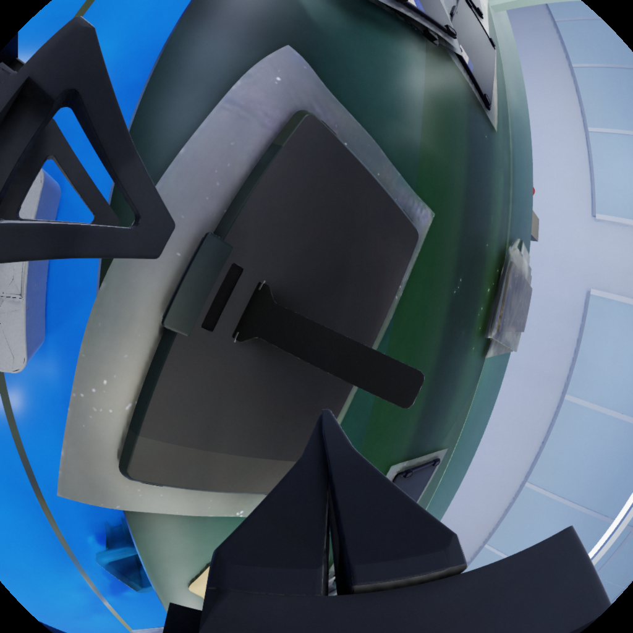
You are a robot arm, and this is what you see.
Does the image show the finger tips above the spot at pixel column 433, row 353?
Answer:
no
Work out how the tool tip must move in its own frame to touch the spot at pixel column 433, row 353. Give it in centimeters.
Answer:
right: 18; down: 14; forward: 28
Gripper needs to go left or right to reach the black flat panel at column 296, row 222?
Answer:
left
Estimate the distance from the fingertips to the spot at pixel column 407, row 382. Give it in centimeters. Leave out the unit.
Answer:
9
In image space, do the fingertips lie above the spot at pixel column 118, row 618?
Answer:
yes
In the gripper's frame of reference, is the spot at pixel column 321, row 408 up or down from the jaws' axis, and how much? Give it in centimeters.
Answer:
down: 11
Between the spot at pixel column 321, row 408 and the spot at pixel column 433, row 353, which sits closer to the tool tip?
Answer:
spot at pixel column 321, row 408
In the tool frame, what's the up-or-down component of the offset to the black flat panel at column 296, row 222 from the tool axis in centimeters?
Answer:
up: 7
